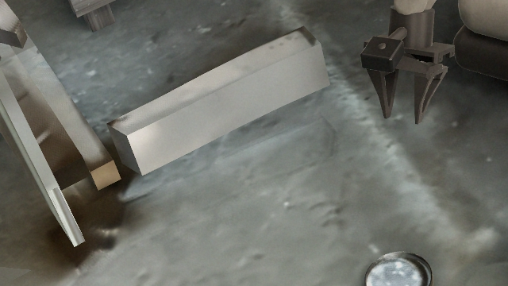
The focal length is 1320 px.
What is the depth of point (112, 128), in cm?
196.1
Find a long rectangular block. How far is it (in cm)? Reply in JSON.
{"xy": [235, 86], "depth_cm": 196.5}
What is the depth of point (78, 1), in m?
2.28
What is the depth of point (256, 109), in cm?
200.8
